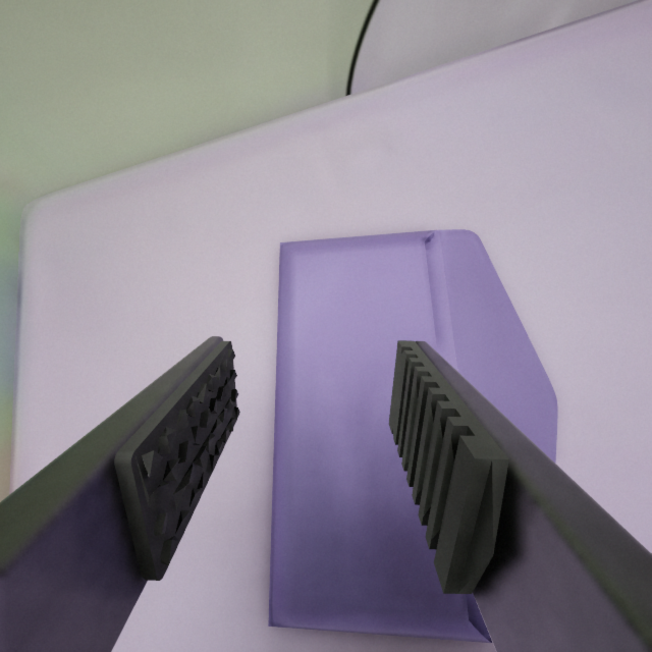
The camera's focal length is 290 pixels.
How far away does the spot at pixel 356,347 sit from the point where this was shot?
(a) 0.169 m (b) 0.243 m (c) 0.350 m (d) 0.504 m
a
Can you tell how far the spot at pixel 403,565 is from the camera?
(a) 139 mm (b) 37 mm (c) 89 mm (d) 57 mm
a
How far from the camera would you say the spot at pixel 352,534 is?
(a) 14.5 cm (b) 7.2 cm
a
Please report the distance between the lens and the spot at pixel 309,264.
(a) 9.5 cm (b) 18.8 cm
b
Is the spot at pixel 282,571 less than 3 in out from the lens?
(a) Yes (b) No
b
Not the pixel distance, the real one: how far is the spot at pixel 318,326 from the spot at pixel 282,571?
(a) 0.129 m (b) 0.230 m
a
